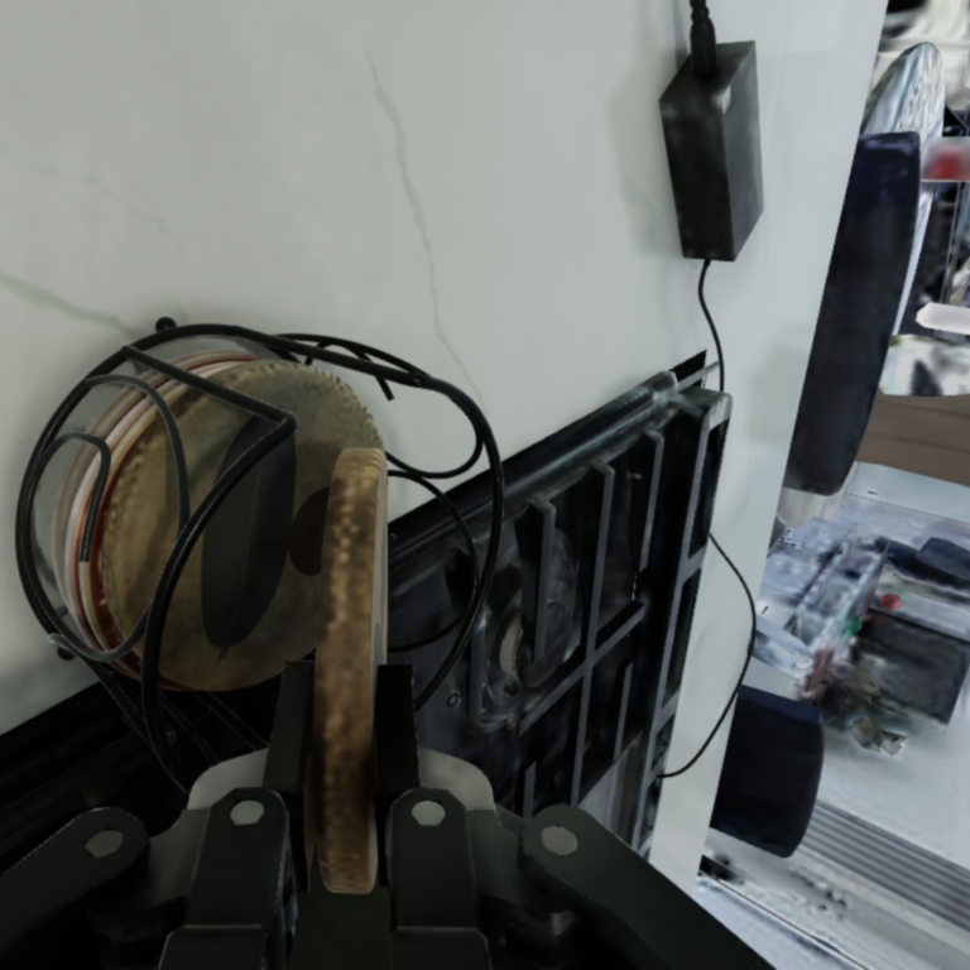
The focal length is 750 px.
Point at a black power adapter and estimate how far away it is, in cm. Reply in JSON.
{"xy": [720, 114], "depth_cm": 38.7}
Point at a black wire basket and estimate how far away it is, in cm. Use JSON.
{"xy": [149, 705], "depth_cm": 15.0}
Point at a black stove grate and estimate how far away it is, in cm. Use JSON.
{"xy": [647, 450], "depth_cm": 45.3}
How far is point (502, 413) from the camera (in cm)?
37.0
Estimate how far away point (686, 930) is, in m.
0.093
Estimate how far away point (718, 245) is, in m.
0.455
